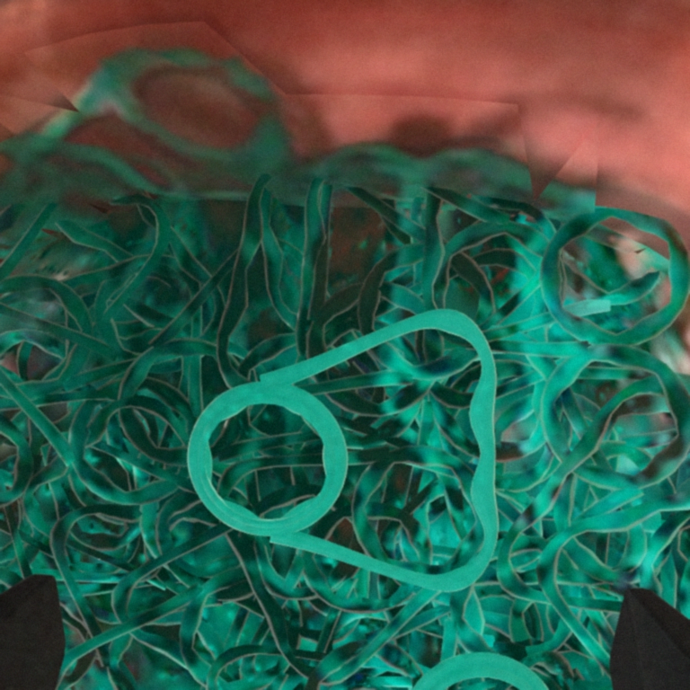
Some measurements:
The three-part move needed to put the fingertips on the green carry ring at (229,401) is 2.4 centimetres left, 0.0 centimetres up and 5.8 centimetres forward.
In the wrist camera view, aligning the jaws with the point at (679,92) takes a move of 5.7 centimetres right and 5.9 centimetres up.
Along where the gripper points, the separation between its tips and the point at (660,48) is 6.0 centimetres.
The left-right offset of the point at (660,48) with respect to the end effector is 5.1 centimetres right.
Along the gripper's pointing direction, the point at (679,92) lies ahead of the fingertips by 6.7 centimetres.
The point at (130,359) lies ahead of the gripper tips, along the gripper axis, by 10.1 centimetres.
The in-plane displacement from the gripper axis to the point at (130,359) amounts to 5.8 centimetres left and 1.3 centimetres down.
